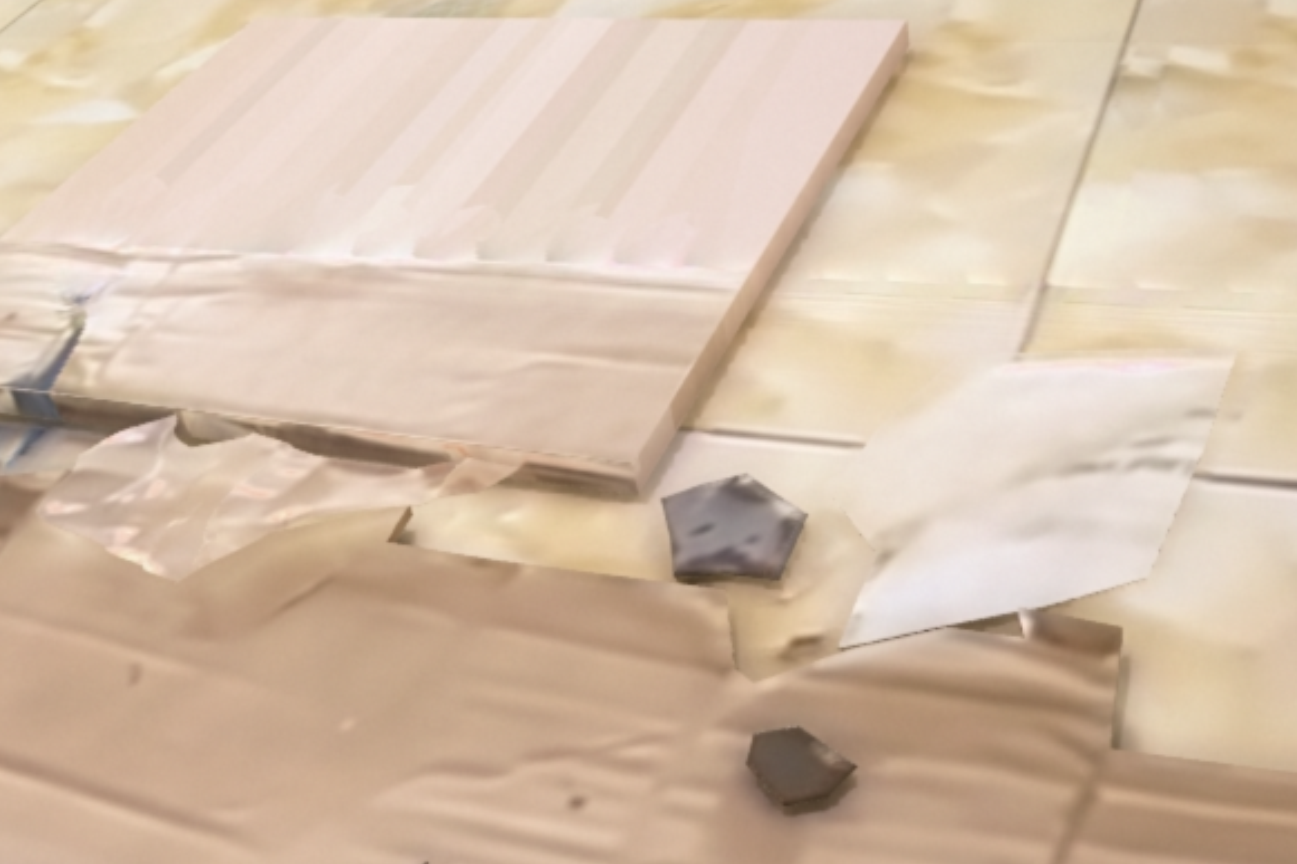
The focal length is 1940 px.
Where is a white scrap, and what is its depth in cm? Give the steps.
Pixel: (1112, 458)
Opposite edges: (839, 504), (1185, 489)
Size in the image = sqrt((1185 - 839)^2 + (504 - 489)^2) = 346 px
Real size: about 8.1 cm
Distance from the camera = focal length * real size / size in the image = 1940 * 8.1 / 346 = 45.4 cm
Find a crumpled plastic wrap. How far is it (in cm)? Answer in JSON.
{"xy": [184, 505], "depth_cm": 52.8}
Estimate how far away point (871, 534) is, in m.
0.471
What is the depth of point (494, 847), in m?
0.408
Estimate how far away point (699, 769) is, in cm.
41.5
